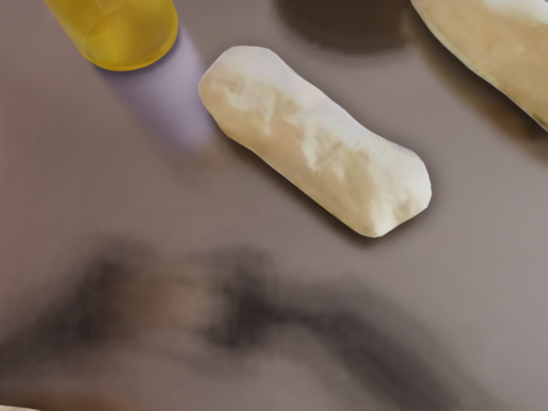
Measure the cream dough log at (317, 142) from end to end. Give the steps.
Real size ≈ 13.2 cm
Endpoints: (212, 65), (415, 214)
Size in pixels = √((415 − 212)² + (214 − 65)²) = 252 px
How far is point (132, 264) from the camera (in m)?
0.180
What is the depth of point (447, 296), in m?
0.158
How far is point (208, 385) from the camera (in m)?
0.155
